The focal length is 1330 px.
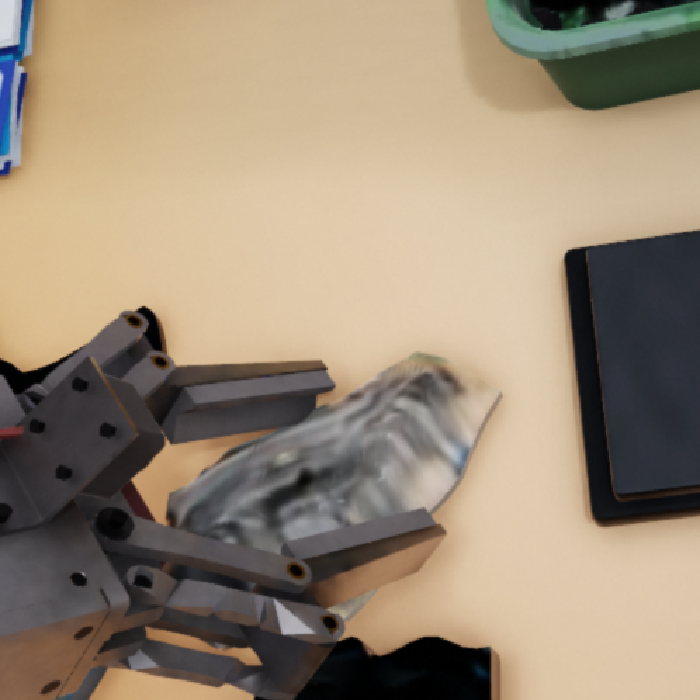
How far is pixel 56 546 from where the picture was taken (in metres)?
0.349

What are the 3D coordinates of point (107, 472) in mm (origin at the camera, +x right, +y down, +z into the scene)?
(-61, 31, 352)

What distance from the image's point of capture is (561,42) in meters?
0.434

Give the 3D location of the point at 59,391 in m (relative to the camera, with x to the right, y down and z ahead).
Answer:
(-0.074, 0.010, 0.356)

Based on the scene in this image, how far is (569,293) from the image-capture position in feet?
1.513

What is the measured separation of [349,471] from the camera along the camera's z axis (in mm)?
456

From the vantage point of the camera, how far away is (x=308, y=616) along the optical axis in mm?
377

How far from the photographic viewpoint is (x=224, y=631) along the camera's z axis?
0.397 meters

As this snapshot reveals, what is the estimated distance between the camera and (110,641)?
367mm

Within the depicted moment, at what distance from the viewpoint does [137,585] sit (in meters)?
0.360

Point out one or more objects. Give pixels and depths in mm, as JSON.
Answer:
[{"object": "black flat rectangular slab", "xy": [678, 413], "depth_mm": 425}]
